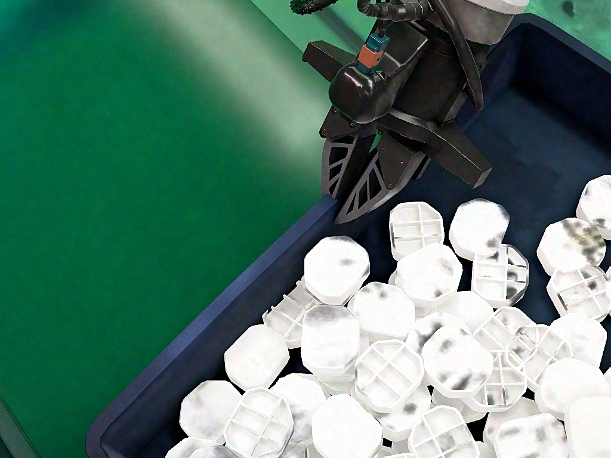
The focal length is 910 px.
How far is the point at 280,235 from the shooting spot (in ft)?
2.386

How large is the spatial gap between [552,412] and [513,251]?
0.127m

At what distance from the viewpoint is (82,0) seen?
84.3 cm

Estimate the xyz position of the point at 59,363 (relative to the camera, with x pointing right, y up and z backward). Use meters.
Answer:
(-0.186, -0.102, -0.684)

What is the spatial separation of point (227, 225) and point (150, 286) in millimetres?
78

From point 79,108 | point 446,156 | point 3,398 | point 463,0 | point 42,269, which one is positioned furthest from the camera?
point 79,108

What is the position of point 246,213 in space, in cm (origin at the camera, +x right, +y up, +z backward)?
(-4.8, 1.2, -73.7)

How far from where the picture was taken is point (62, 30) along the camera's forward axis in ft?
2.716

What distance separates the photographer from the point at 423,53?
537 mm

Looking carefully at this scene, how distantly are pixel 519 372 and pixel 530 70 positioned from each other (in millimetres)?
256

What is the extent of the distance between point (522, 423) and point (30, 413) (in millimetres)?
353

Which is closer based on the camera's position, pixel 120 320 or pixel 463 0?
pixel 463 0

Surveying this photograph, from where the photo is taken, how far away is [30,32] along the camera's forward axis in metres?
0.828

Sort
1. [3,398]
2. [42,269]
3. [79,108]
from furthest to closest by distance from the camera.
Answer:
[79,108] > [42,269] > [3,398]

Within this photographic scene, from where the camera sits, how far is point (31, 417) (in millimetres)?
666

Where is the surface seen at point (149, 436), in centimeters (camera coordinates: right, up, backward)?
(-10.8, -14.4, -62.9)

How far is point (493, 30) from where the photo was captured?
53.6 cm

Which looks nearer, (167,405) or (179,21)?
(167,405)

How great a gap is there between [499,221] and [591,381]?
0.138 meters

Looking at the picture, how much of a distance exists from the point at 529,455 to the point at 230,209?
12.01 inches

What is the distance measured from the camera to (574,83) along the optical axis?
0.701 meters

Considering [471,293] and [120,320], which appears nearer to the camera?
[471,293]

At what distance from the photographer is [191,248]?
72.4 centimetres
